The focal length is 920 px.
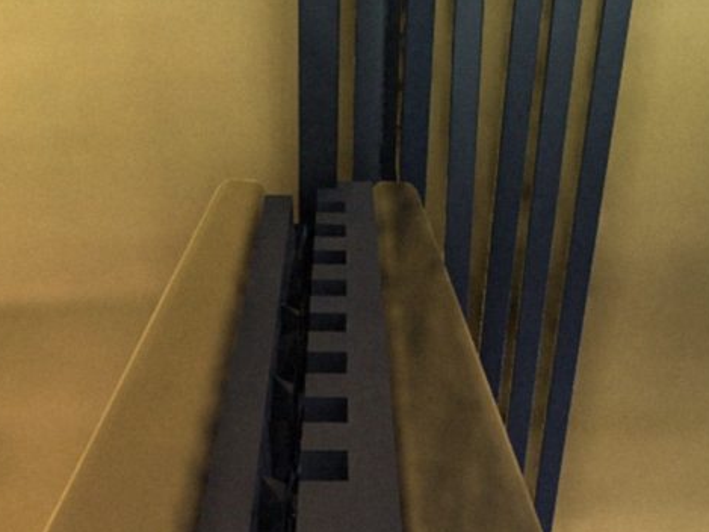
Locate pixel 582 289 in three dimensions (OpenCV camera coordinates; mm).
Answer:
(25, 3, 101)

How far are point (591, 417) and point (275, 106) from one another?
5.4 cm

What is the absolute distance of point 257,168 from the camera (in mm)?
97

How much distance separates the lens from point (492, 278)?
3.94 inches

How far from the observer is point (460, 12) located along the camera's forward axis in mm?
86

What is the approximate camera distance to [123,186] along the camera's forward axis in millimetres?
97

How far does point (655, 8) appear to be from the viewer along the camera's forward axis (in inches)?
3.55

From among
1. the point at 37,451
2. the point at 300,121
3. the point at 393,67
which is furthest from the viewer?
the point at 37,451

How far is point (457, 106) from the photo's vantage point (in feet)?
0.29

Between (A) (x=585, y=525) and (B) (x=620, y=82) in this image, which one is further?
(A) (x=585, y=525)

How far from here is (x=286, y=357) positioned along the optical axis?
52 mm

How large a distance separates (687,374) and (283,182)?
0.05 metres

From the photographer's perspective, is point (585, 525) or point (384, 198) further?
point (585, 525)

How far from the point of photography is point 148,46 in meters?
0.09

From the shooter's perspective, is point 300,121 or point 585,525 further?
point 585,525

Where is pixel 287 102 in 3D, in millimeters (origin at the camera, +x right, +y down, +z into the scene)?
(-7, -17, 94)

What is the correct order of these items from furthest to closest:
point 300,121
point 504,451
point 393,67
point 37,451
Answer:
point 37,451
point 393,67
point 300,121
point 504,451

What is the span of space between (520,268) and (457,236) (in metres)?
0.01

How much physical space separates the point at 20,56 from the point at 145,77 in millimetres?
12

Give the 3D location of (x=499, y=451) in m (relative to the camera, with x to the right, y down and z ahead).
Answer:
(0.006, 0.008, 0.040)

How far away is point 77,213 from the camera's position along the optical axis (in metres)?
0.10

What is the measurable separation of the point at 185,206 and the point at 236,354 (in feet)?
0.17

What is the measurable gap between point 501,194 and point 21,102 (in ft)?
0.16
